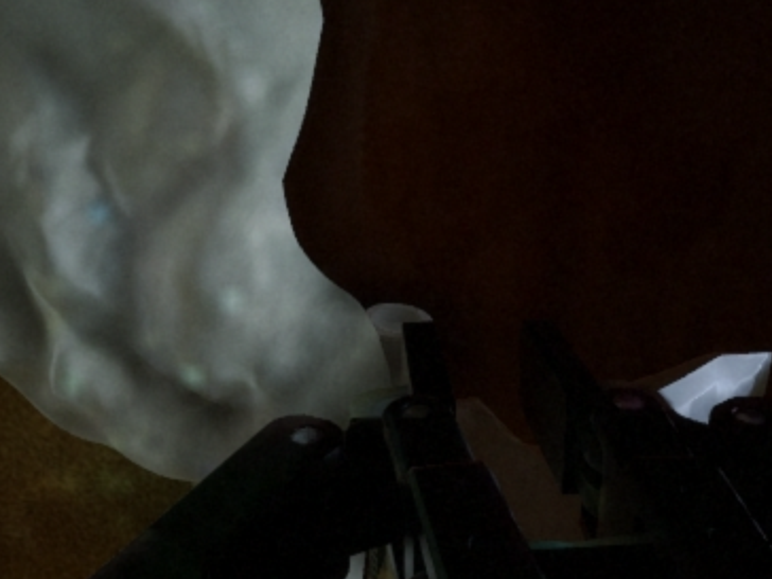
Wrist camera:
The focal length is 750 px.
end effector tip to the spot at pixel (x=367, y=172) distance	5.0 centimeters.
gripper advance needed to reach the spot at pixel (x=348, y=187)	2.1 centimeters.
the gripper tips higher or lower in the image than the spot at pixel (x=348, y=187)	Lower.
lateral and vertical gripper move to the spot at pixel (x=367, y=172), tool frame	Left: 2.4 centimeters, up: 4.0 centimeters.
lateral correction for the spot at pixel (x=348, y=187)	Left.
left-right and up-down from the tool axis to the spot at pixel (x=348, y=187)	Left: 2.8 centimeters, up: 3.6 centimeters.
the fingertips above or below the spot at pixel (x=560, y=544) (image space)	Above.
